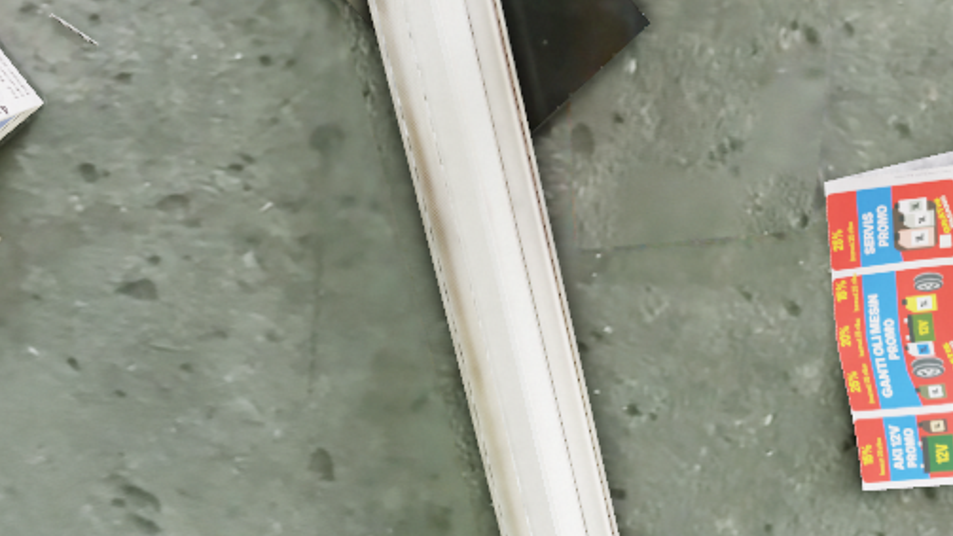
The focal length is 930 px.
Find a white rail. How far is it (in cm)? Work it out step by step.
Position in the image: (457, 69)
Edge pixels: (411, 171), (532, 142)
Apparent size = sqrt((532 - 411)**2 + (171 - 142)**2) = 124 px
Real size ~ 7.7 cm
Distance = focal length * real size / apparent size = 930 * 7.7 / 124 = 57.8 cm
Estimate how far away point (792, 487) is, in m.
0.623
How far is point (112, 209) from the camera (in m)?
0.637
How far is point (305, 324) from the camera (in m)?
0.639
